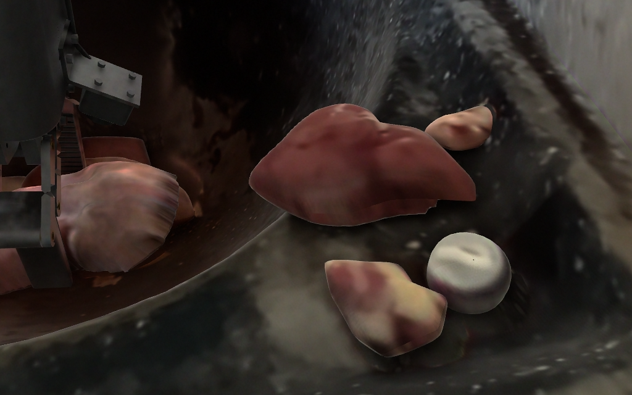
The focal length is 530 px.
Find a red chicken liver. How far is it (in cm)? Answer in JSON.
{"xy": [387, 174], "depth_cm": 20.6}
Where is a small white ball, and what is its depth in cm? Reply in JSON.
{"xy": [479, 286], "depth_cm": 18.0}
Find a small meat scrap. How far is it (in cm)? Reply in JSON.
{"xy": [381, 321], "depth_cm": 17.1}
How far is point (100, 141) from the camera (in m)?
0.484
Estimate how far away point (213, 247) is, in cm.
40.7
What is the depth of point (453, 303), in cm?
18.5
